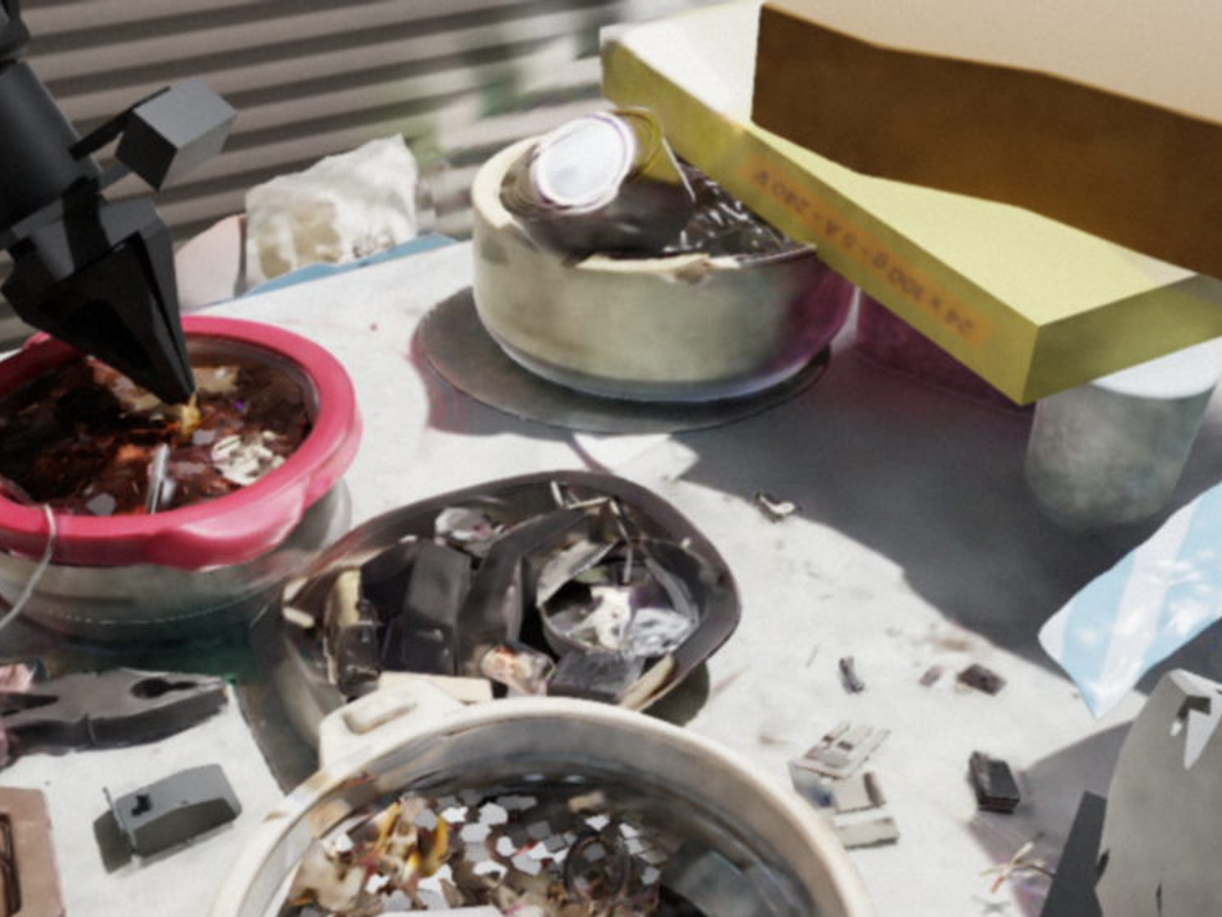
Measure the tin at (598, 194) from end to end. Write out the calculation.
True span ≈ 8.8 cm
Edges: (524, 230), (674, 158)
Span in pixels = sqrt((674 - 524)^2 + (230 - 158)^2) = 166 px
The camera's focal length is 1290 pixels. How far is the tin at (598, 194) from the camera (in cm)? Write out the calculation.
Depth = focal length * true span / span in pixels = 1290 * 8.8 / 166 = 68.4 cm
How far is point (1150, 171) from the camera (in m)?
0.53
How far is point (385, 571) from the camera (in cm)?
55.7
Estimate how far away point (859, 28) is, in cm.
60.5
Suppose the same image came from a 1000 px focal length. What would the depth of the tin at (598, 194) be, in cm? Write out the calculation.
Depth = focal length * true span / span in pixels = 1000 * 8.8 / 166 = 53.0 cm
